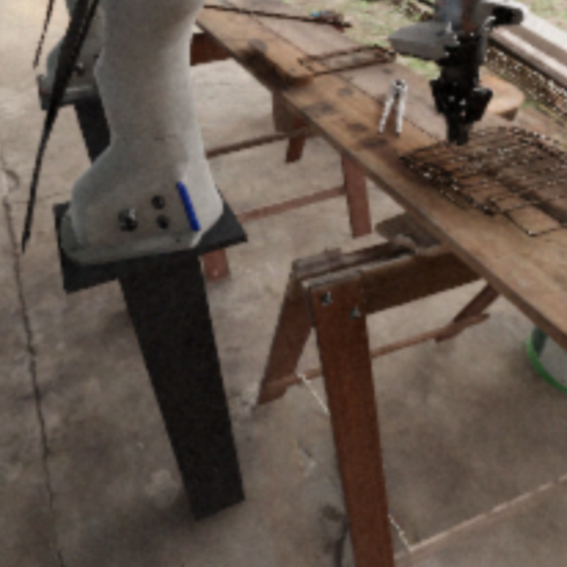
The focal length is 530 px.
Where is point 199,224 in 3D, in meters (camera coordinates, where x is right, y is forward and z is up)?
(-0.111, 0.706, 0.084)

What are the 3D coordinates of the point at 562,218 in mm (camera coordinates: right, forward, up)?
(381, 711, 93)

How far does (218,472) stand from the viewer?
1118 millimetres

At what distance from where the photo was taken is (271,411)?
1.399m

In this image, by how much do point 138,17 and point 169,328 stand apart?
45.7cm

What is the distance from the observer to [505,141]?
878 millimetres

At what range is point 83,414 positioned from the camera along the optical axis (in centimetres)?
141.4

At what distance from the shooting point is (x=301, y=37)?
4.453 feet

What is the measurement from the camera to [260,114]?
8.852ft

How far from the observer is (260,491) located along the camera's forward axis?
1253 mm

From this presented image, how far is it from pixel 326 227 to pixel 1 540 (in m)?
1.300

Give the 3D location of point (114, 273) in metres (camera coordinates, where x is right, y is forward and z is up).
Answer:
(-0.210, 0.669, 0.018)

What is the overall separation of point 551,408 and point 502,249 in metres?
0.890

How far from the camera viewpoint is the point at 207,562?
1.153 metres

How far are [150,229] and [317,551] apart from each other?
0.810 metres

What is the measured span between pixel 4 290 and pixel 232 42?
3.557ft

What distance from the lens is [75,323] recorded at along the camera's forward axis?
1639 millimetres
